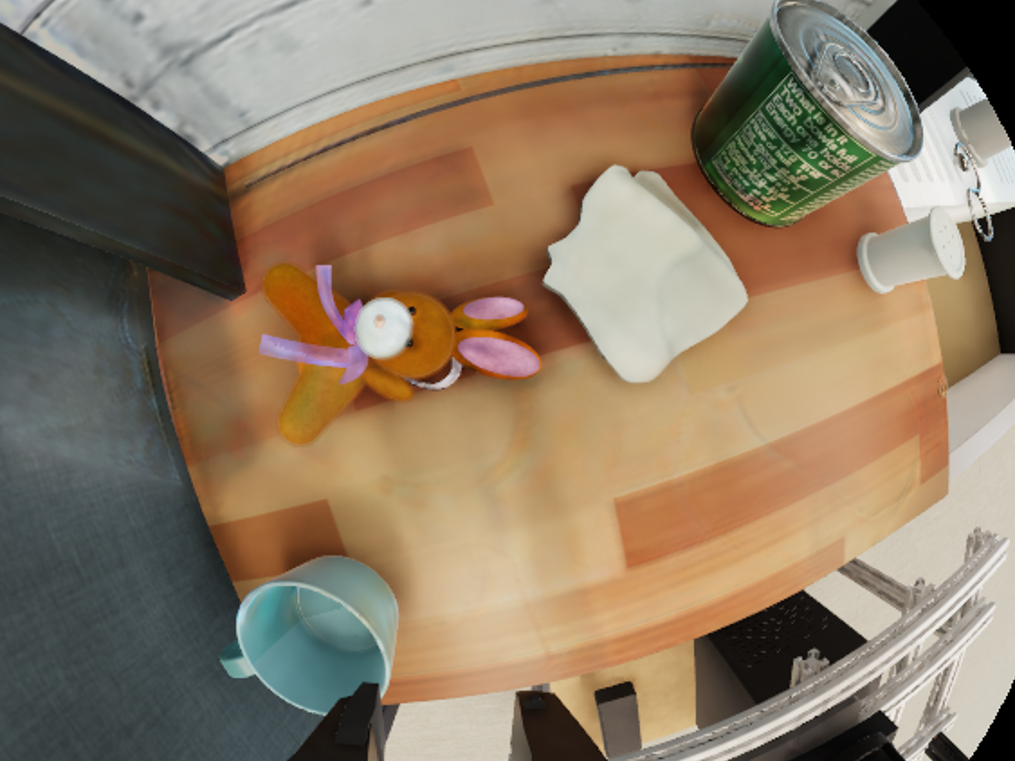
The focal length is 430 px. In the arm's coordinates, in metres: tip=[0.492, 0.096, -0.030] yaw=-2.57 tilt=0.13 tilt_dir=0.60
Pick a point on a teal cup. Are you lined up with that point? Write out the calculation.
Teal cup: pixel (282, 619)
Going straight down, the gripper lands at: (468, 604)
Offset right in the image ≈ -0.078 m
Offset up in the image ≈ -0.010 m
Image right, in the arm's axes = (cos(yaw), sin(yaw)) = (cos(-2.57), sin(-2.57)) = (-0.841, -0.541)
Image up, in the arm's axes = (-sin(yaw), cos(yaw)) = (0.541, -0.841)
Move = offset right · image right + offset up · image up = -0.078 · (-0.841, -0.541) + (-0.010) · (0.541, -0.841) = (0.060, 0.051) m
Target = tip + move = (0.492, 0.096) + (0.060, 0.051) = (0.552, 0.147) m
Length of the move = √(0.060² + 0.051²) = 0.079 m
Lined up (within 0.02 m)? 0.079 ≥ 0.02, so no
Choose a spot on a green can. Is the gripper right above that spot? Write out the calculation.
Green can: pixel (750, 143)
Going straight down, the gripper lands at: (468, 604)
Offset right in the image ≈ 0.100 m
Offset up in the image ≈ 0.172 m
Image right, in the arm's axes = (cos(yaw), sin(yaw)) = (cos(-2.57), sin(-2.57)) = (-0.841, -0.541)
Image up, in the arm's axes = (-sin(yaw), cos(yaw)) = (0.541, -0.841)
Move = offset right · image right + offset up · image up = 0.100 · (-0.841, -0.541) + 0.172 · (0.541, -0.841) = (0.009, -0.199) m
Target = tip + move = (0.492, 0.096) + (0.009, -0.199) = (0.501, -0.103) m
Length of the move = √(0.009² + (-0.199)²) = 0.199 m
Lined up (within 0.02 m)? 0.199 ≥ 0.02, so no
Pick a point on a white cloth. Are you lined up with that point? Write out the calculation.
White cloth: pixel (660, 294)
Going straight down, the gripper lands at: (468, 604)
Offset right in the image ≈ 0.070 m
Offset up in the image ≈ 0.122 m
Image right, in the arm's axes = (cos(yaw), sin(yaw)) = (cos(-2.57), sin(-2.57)) = (-0.841, -0.541)
Image up, in the arm's axes = (-sin(yaw), cos(yaw)) = (0.541, -0.841)
Move = offset right · image right + offset up · image up = 0.070 · (-0.841, -0.541) + 0.122 · (0.541, -0.841) = (0.007, -0.140) m
Target = tip + move = (0.492, 0.096) + (0.007, -0.140) = (0.499, -0.044) m
Length of the move = √(0.007² + (-0.140)²) = 0.140 m
Lined up (within 0.02 m)? 0.140 ≥ 0.02, so no
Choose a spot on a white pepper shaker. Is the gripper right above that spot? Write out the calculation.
White pepper shaker: pixel (896, 258)
Going straight down, the gripper lands at: (468, 604)
Offset right in the image ≈ 0.187 m
Offset up in the image ≈ 0.147 m
Image right, in the arm's axes = (cos(yaw), sin(yaw)) = (cos(-2.57), sin(-2.57)) = (-0.841, -0.541)
Image up, in the arm's axes = (-sin(yaw), cos(yaw)) = (0.541, -0.841)
Move = offset right · image right + offset up · image up = 0.187 · (-0.841, -0.541) + 0.147 · (0.541, -0.841) = (-0.078, -0.225) m
Target = tip + move = (0.492, 0.096) + (-0.078, -0.225) = (0.414, -0.129) m
Length of the move = √((-0.078)² + (-0.225)²) = 0.238 m
Lined up (within 0.02 m)? 0.238 ≥ 0.02, so no
